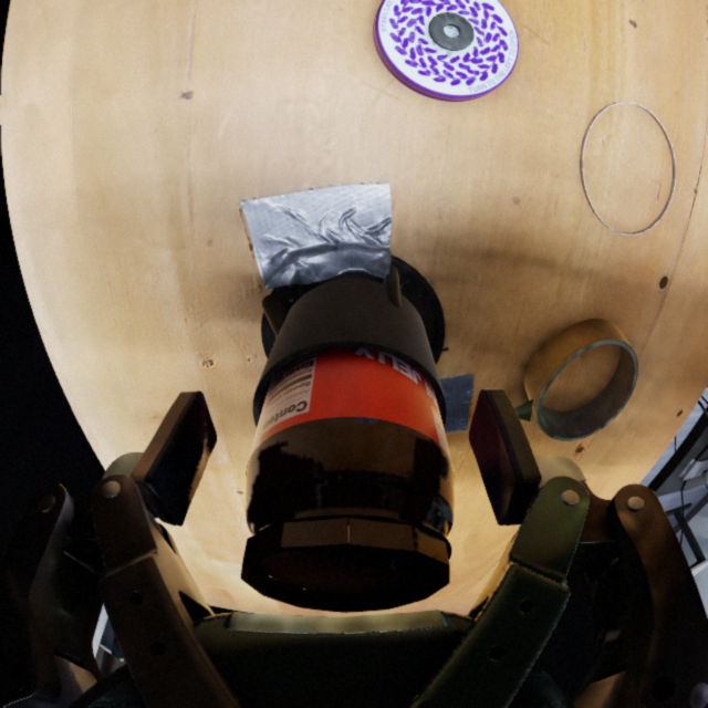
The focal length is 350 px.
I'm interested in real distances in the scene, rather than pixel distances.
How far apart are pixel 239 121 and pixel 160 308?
0.114m

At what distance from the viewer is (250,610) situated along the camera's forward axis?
1.675ft

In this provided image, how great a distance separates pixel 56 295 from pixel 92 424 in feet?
0.400

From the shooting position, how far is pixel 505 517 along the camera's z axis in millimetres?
77

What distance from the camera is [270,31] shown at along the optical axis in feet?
0.352

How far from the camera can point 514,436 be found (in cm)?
8.0

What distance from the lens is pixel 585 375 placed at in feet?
0.696

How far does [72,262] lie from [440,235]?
0.716 ft

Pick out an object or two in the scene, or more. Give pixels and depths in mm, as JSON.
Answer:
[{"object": "black holder", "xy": [321, 301], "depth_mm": 150}, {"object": "dark brown container", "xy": [335, 445], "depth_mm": 87}]

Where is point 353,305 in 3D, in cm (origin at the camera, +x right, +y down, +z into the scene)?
(0.0, -1.9, 14.1)

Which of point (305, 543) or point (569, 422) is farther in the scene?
point (569, 422)

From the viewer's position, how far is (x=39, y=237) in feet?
0.501

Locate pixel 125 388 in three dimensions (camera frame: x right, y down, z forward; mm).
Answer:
(-167, 25, 218)

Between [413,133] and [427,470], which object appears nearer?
[427,470]

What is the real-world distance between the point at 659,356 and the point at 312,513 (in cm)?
28.4

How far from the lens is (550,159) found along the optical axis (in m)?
0.138

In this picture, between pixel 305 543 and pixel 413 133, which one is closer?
pixel 305 543

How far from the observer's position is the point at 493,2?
9.0 centimetres
